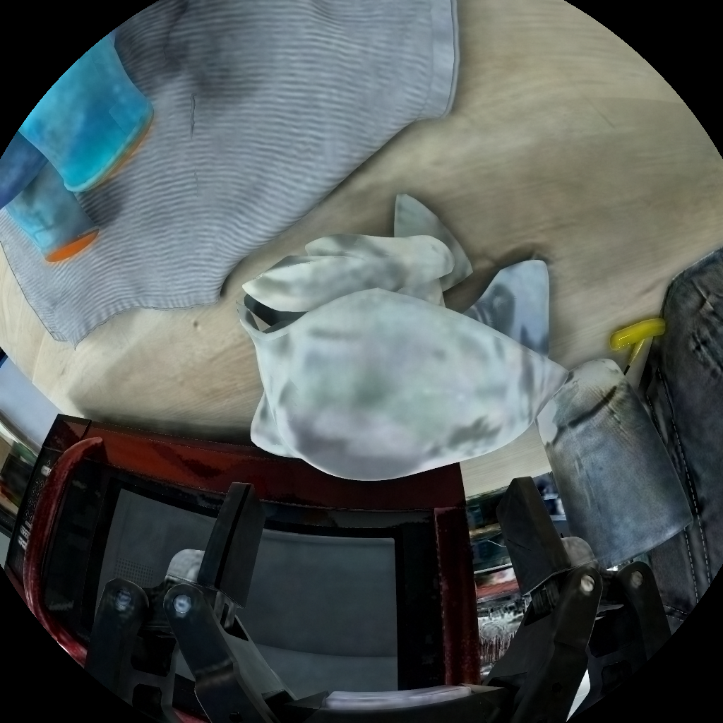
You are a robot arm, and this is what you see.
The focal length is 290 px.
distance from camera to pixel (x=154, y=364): 7.5 in.
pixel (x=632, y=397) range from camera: 5.9 in.
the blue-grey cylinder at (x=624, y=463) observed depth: 4.8 in.
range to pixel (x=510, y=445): 10.7 in.
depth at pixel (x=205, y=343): 6.9 in.
